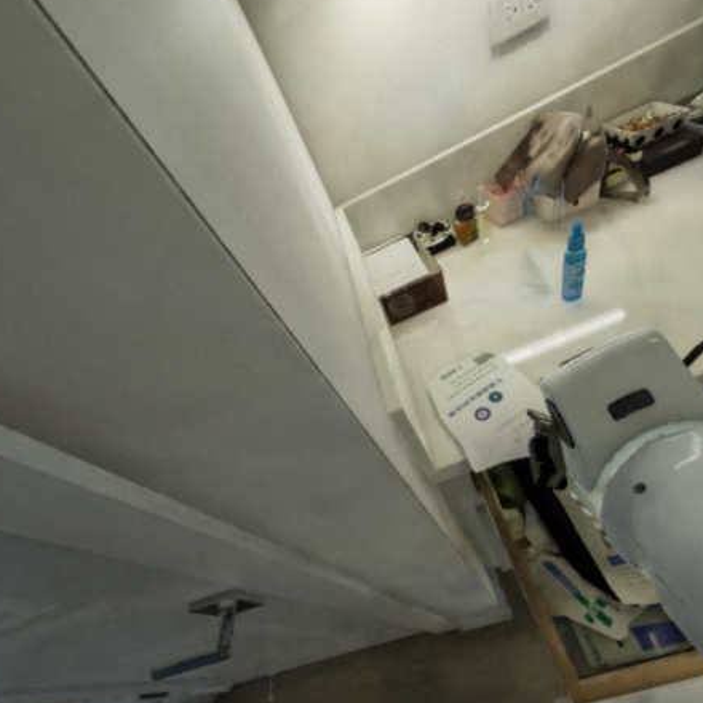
closer to viewer the blue plastic bottle near column 569, row 278 vs the grey brown bag near column 579, row 170: The blue plastic bottle.
farther target (the spot at pixel column 74, row 326, the patterned tray near column 657, row 133): The patterned tray near column 657, row 133.
depth at the spot at pixel column 583, row 96: 749 millimetres.
direct distance the patterned tray near column 657, row 133–the grey brown bag near column 579, row 170: 240 millimetres.
camera range to the spot at pixel column 465, row 297: 659 millimetres.
deeper object, the spot at pixel column 34, row 357 vs the spot at pixel column 8, row 665: The spot at pixel column 8, row 665.
distance camera to the spot at pixel column 598, row 82: 737 millimetres.
the spot at pixel column 411, row 681 depth value: 856 millimetres.
